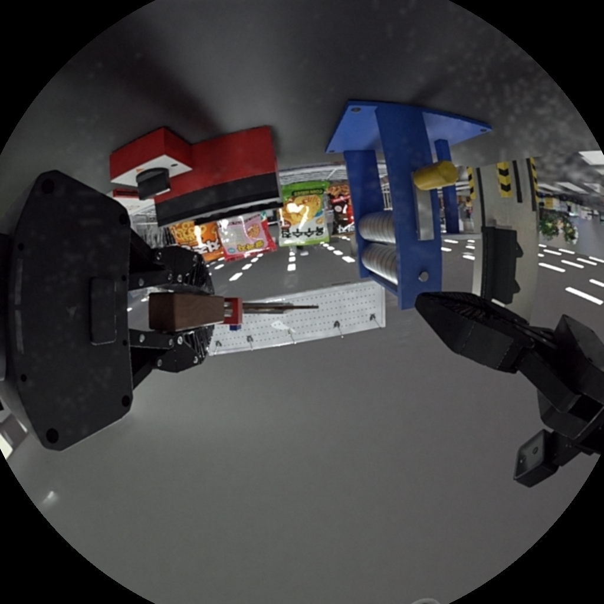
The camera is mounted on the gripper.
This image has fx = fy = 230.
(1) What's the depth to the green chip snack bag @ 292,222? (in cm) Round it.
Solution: 66 cm
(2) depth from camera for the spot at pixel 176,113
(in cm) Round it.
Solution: 13 cm
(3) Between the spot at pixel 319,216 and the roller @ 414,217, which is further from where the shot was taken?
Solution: the spot at pixel 319,216
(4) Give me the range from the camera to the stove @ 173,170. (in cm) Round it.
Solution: 19 cm
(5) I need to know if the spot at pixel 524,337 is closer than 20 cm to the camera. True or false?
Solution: true
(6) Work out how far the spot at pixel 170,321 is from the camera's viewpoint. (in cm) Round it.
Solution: 12 cm
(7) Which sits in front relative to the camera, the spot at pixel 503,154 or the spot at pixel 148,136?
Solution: the spot at pixel 148,136
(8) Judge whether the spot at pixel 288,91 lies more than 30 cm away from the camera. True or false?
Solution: false
